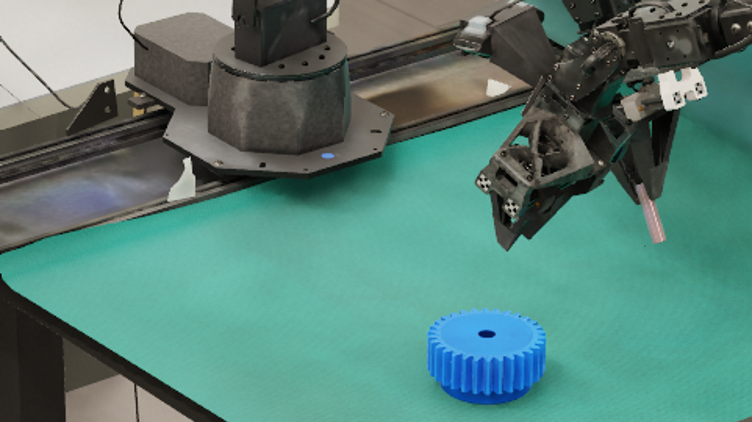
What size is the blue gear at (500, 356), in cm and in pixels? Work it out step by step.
Real size ≈ 9.7 cm
Edges: (427, 356), (545, 356)
Size in pixels = 545 − 427 = 118 px
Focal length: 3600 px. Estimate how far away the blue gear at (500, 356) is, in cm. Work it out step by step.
Depth = focal length × real size / size in pixels = 3600 × 9.7 / 118 = 295.9 cm
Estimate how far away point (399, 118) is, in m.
3.483
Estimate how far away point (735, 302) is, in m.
3.138
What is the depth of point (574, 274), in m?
3.180
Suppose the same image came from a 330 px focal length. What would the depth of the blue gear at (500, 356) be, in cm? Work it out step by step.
Depth = focal length × real size / size in pixels = 330 × 9.7 / 118 = 27.1 cm
